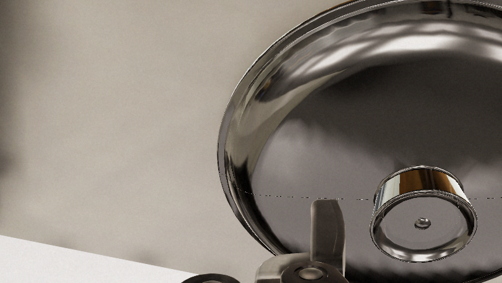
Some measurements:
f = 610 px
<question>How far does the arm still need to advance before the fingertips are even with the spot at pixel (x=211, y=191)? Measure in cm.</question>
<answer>3.6</answer>
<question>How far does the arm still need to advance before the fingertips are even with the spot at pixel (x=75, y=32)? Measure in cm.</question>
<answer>1.3</answer>
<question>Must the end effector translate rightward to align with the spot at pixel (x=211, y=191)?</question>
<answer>no</answer>
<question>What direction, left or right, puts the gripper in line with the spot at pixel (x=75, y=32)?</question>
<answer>left</answer>
